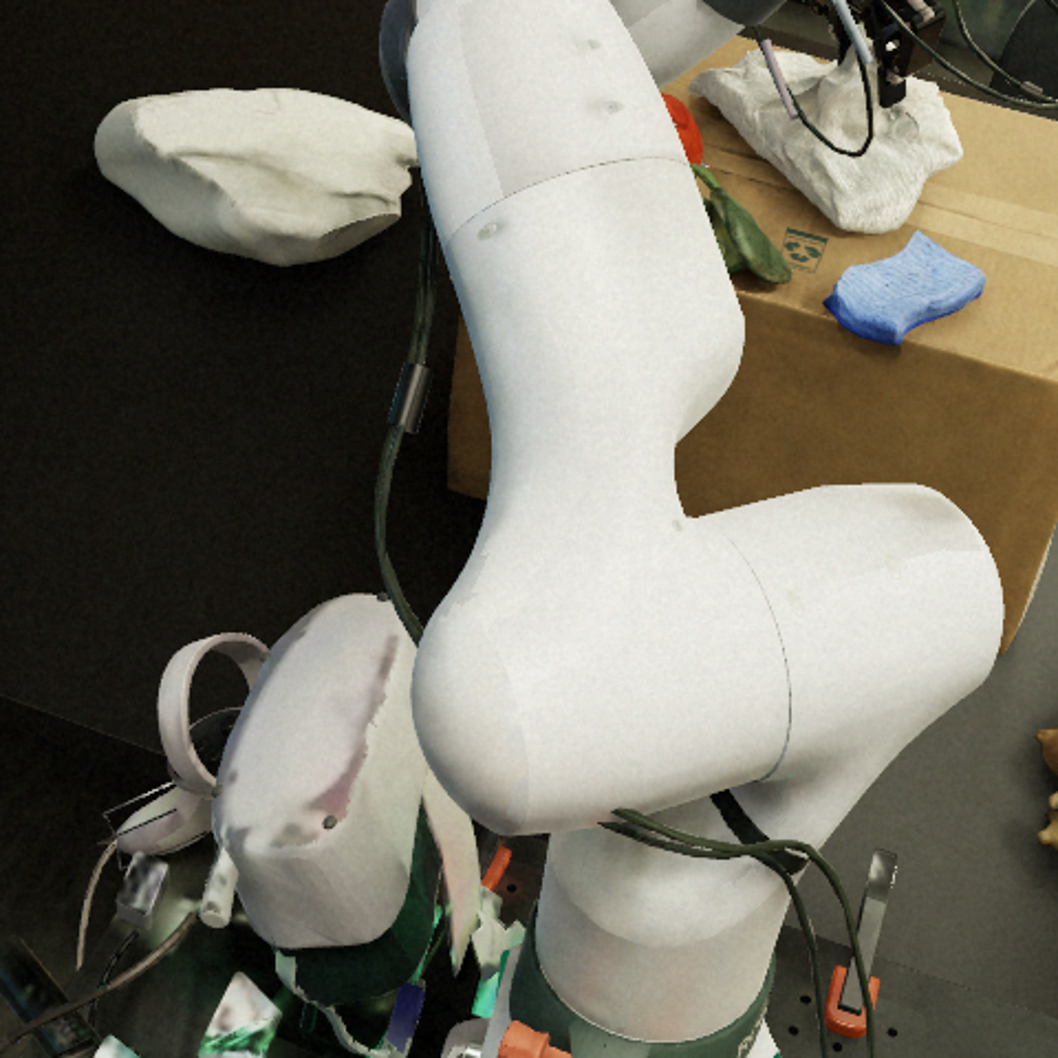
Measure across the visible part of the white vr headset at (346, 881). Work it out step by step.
Physical span: about 22.0 cm
Edge pixels: (260, 656), (409, 1047)
Span in pixels = sqrt((409 - 260)^2 + (1047 - 656)^2) = 418 px
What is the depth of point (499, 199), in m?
0.82
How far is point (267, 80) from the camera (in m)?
2.06
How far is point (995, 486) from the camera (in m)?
1.50
